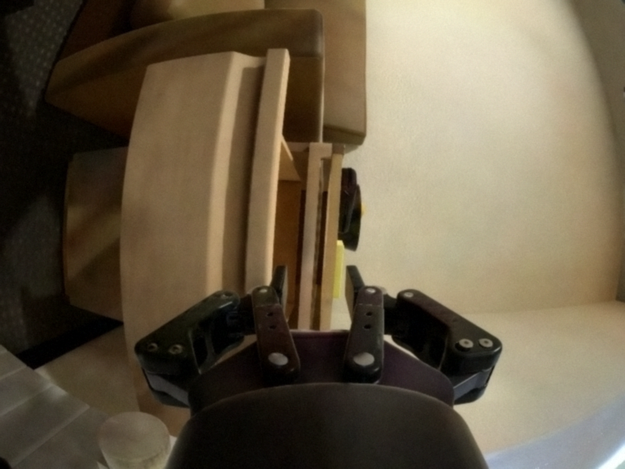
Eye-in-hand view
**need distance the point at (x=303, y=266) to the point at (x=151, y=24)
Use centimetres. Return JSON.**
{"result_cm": 53.6}

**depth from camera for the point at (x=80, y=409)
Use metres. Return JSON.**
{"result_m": 0.185}

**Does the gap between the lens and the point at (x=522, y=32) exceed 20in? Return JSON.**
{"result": true}

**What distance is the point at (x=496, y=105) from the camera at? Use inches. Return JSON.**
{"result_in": 40.7}

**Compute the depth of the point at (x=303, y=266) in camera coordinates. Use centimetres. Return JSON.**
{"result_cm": 47.3}

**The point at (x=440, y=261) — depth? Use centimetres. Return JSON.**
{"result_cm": 106.9}

